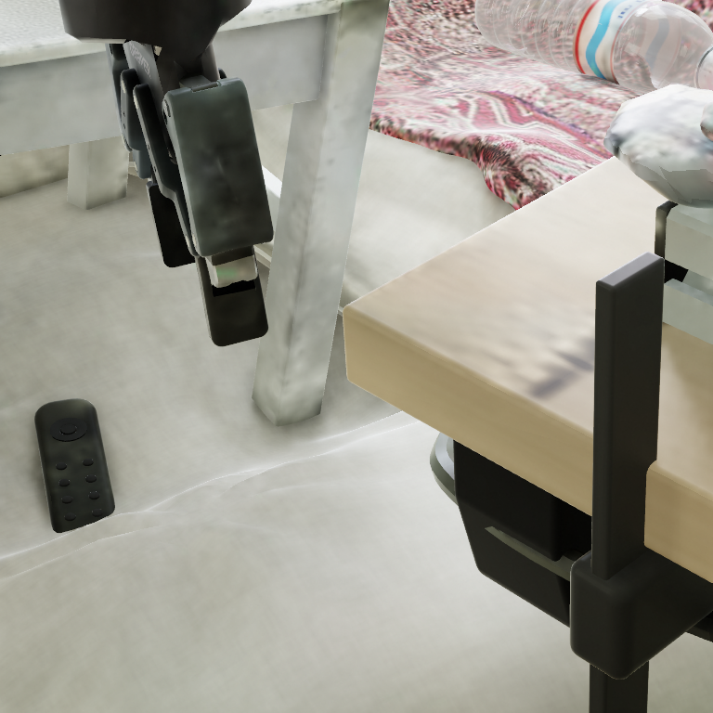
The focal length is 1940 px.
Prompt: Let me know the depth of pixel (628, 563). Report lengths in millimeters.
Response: It's 499 millimetres away.

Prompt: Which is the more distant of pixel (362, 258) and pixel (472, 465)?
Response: Pixel (362, 258) is more distant.

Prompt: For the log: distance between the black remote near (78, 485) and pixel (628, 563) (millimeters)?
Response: Looks like 590 millimetres.

